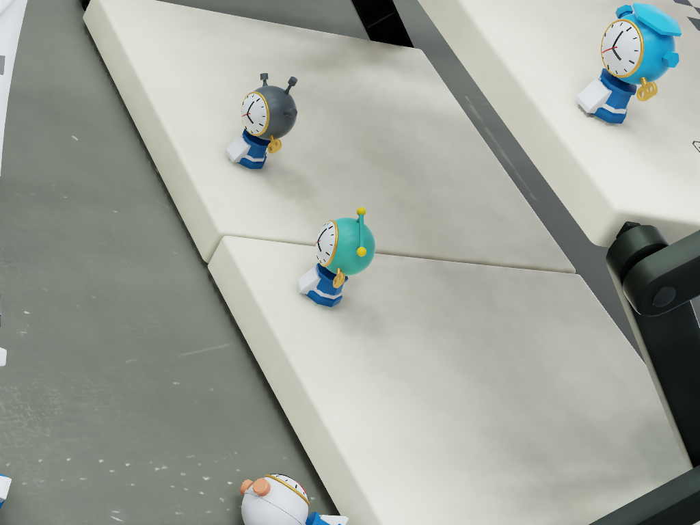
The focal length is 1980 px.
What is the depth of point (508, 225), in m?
1.168
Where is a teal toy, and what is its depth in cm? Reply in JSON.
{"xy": [348, 248], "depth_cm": 98.6}
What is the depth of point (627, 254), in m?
0.764
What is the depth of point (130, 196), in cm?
106.1
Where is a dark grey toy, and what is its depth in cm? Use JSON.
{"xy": [264, 123], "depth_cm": 106.6}
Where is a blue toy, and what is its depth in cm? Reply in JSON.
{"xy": [644, 44], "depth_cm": 80.5}
